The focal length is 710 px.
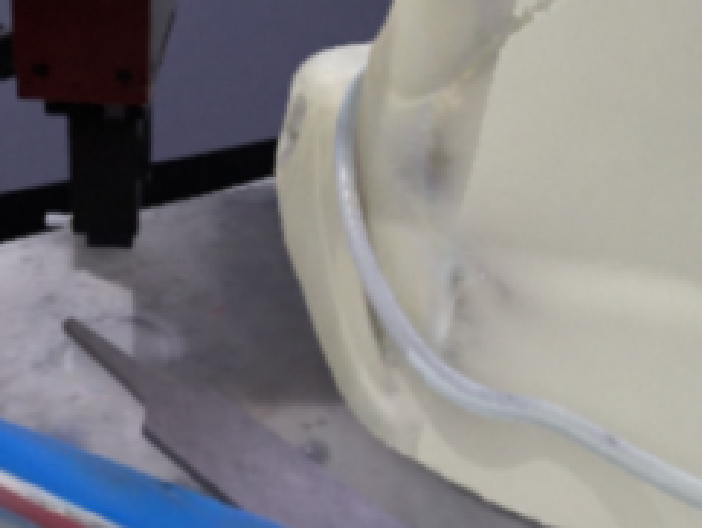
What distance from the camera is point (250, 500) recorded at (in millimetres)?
214

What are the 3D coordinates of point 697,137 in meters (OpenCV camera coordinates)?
(0.091, -0.035, 0.201)

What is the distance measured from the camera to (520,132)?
0.689 feet

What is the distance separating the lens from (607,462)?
0.225 meters

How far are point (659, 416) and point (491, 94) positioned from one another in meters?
0.102

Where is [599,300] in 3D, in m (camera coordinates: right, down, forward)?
(0.069, 0.009, 0.218)

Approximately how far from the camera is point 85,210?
0.287 meters

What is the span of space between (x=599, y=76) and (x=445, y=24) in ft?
0.160

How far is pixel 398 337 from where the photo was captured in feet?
0.753

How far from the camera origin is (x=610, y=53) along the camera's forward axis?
194 millimetres

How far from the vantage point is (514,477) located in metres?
0.231

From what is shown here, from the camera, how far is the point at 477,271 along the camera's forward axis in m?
0.229

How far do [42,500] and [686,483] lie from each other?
0.168m

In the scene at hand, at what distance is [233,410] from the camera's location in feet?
0.795

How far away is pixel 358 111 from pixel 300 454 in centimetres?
12.8

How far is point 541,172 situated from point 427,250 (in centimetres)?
4.5

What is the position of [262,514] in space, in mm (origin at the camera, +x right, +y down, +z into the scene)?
(-26, 69, 211)

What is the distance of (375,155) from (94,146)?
113 mm
